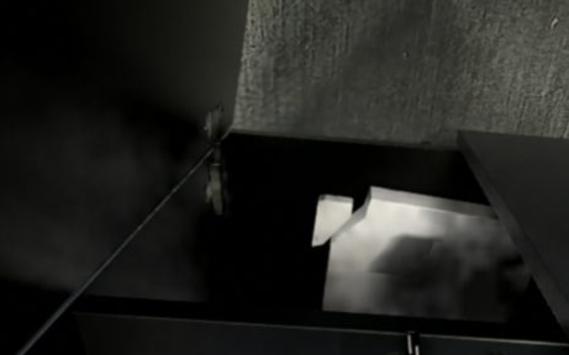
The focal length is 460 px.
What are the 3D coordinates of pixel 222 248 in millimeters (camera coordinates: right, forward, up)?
(-73, 608, -96)

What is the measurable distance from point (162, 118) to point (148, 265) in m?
0.116

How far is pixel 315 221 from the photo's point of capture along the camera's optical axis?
2.110 ft

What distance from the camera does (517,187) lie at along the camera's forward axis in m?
0.403

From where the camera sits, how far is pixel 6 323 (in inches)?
8.87

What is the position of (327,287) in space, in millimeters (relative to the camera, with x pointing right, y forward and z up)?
(63, 628, -156)

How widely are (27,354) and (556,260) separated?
0.316m

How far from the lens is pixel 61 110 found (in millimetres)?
240

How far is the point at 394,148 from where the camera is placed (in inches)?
23.19

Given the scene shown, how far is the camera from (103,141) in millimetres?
286

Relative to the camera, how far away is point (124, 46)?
0.290 meters

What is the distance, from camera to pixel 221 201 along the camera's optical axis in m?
0.548

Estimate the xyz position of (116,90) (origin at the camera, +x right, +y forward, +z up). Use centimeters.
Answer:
(-8.9, 29.1, 4.4)

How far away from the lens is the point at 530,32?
622mm

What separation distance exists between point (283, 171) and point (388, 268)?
189 mm

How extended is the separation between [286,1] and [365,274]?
377mm

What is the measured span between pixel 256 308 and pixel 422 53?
0.496m
